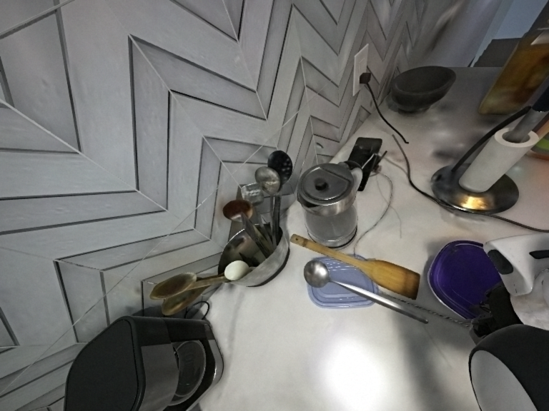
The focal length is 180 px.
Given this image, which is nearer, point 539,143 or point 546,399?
point 546,399

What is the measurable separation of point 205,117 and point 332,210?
308 mm

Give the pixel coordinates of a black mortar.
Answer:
(416, 83)

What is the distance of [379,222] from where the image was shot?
55.3cm

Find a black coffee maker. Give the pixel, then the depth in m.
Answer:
(136, 355), 0.307 m

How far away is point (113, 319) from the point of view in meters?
0.381

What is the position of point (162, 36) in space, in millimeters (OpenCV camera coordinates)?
(-152, -230, 244)

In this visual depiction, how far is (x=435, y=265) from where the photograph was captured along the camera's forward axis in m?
0.408

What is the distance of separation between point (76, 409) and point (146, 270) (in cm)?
21.5

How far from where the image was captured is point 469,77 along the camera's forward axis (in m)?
0.768

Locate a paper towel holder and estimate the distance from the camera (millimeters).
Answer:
[491,189], 493 millimeters

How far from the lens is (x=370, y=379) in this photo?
0.382 m

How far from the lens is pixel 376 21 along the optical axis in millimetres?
553

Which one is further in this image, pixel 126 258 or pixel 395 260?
pixel 395 260

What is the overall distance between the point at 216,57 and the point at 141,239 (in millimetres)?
354

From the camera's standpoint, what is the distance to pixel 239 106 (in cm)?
36.7

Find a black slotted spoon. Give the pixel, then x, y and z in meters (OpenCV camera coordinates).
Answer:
[284, 161], at (0.024, -0.100, 0.411)

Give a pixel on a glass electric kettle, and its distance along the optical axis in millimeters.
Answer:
(338, 204), 373 millimeters

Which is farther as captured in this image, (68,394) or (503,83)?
(503,83)

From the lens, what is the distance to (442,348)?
375 millimetres

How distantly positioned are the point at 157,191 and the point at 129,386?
31.5 cm

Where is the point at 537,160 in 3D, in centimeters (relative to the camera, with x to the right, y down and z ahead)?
(75.2, -13.0, 51.4)

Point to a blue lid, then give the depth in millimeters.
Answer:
(339, 296), 417 millimeters
